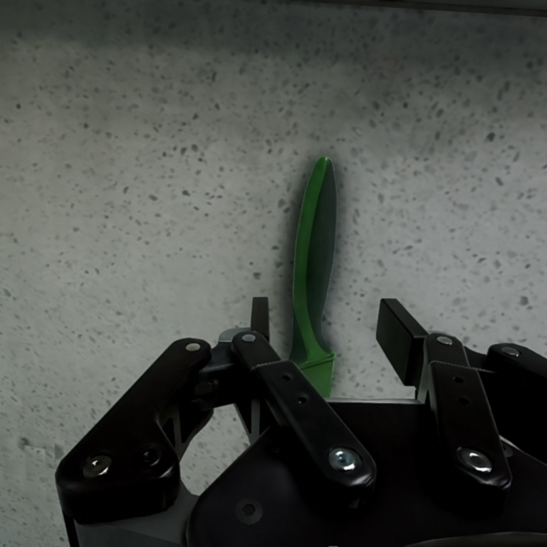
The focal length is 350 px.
Please give the horizontal and the vertical move that line up the jaws with the spot at [506, 293]. Use inches. Roughly is fine.
Answer:
4 inches to the right, then 0 inches up
Sideways distance, fingertips to the spot at [267, 241] (inches)? Roughly is fine.
Answer:
1 inch to the left
Relative to the claw's center line in the wrist camera, how far up or down is the spot at [267, 241] (inches)? Roughly is fine.
Answer:
1 inch up
how far ahead of the gripper tips is the green knife @ [309, 266] along its axis
Use inches. Roughly is fine.
Answer:
1 inch
Determine the axial distance between the fingertips and the spot at [506, 293]. Use inches. Roughly is fine.
Answer:
1 inch
